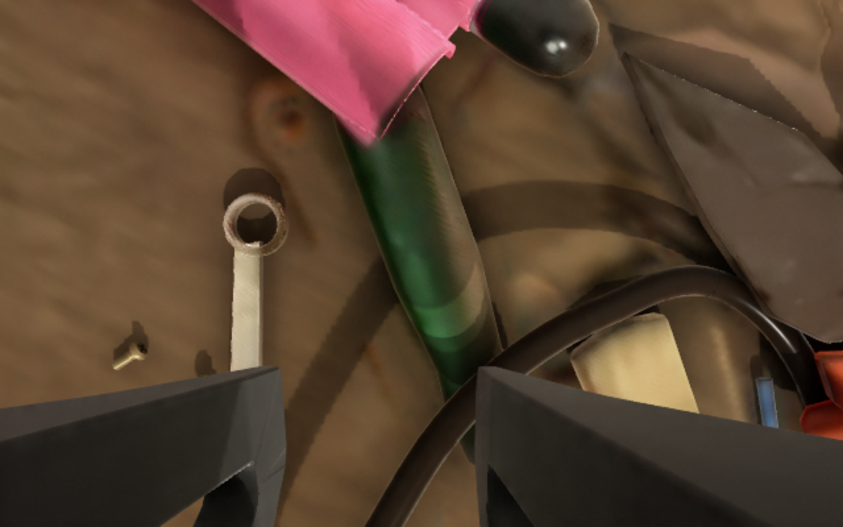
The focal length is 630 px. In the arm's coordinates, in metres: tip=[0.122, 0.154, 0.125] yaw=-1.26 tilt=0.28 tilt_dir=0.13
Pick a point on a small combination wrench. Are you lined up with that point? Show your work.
Small combination wrench: at (243, 308)
Going straight down, the gripper lands at: (384, 350)
Gap right in the image ≈ -0.030 m
Gap up in the image ≈ 0.010 m
Image right, in the arm's axes = (cos(yaw), sin(yaw)) = (cos(-1.26), sin(-1.26)) = (0.306, -0.952)
Image up, in the arm's axes = (-sin(yaw), cos(yaw)) = (0.952, 0.306)
Move = gap right × image right + gap up × image up = -0.030 × (0.306, -0.952) + 0.010 × (0.952, 0.306) = (0.000, 0.032) m
Goal = tip + move = (0.122, 0.154) + (0.000, 0.032) = (0.122, 0.186) m
Length of the move = √(0.000² + 0.032²) = 0.032 m
Lined up (within 0.02 m)? 0.032 ≥ 0.02, so no
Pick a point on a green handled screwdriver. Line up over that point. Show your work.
Green handled screwdriver: at (407, 196)
Going straight down, the gripper lands at: (384, 350)
Gap right in the image ≈ 0.005 m
Gap up in the image ≈ 0.033 m
Image right, in the arm's axes = (cos(yaw), sin(yaw)) = (cos(-1.26), sin(-1.26)) = (0.306, -0.952)
Image up, in the arm's axes = (-sin(yaw), cos(yaw)) = (0.952, 0.306)
Move = gap right × image right + gap up × image up = 0.005 × (0.306, -0.952) + 0.033 × (0.952, 0.306) = (0.033, 0.005) m
Goal = tip + move = (0.122, 0.154) + (0.033, 0.005) = (0.155, 0.159) m
Length of the move = √(0.033² + 0.005²) = 0.033 m
Lined up before moving (within 0.02 m)? 0.033 ≥ 0.02, so no
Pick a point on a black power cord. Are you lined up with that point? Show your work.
Black power cord: at (663, 281)
Going straight down, the gripper lands at: (384, 350)
Gap right in the image ≈ 0.058 m
Gap up in the image ≈ 0.016 m
Image right, in the arm's axes = (cos(yaw), sin(yaw)) = (cos(-1.26), sin(-1.26)) = (0.306, -0.952)
Image up, in the arm's axes = (-sin(yaw), cos(yaw)) = (0.952, 0.306)
Move = gap right × image right + gap up × image up = 0.058 × (0.306, -0.952) + 0.016 × (0.952, 0.306) = (0.033, -0.050) m
Goal = tip + move = (0.122, 0.154) + (0.033, -0.050) = (0.155, 0.104) m
Length of the move = √(0.033² + (-0.050)²) = 0.060 m
Lined up (within 0.02 m)? 0.060 ≥ 0.02, so no
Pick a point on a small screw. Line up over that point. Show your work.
Small screw: at (140, 349)
Going straight down, the gripper lands at: (384, 350)
Gap right in the image ≈ -0.052 m
Gap up in the image ≈ 0.001 m
Image right, in the arm's axes = (cos(yaw), sin(yaw)) = (cos(-1.26), sin(-1.26)) = (0.306, -0.952)
Image up, in the arm's axes = (-sin(yaw), cos(yaw)) = (0.952, 0.306)
Move = gap right × image right + gap up × image up = -0.052 × (0.306, -0.952) + 0.001 × (0.952, 0.306) = (-0.015, 0.050) m
Goal = tip + move = (0.122, 0.154) + (-0.015, 0.050) = (0.107, 0.204) m
Length of the move = √((-0.015)² + 0.050²) = 0.052 m
Lined up before moving (within 0.02 m)? 0.052 ≥ 0.02, so no
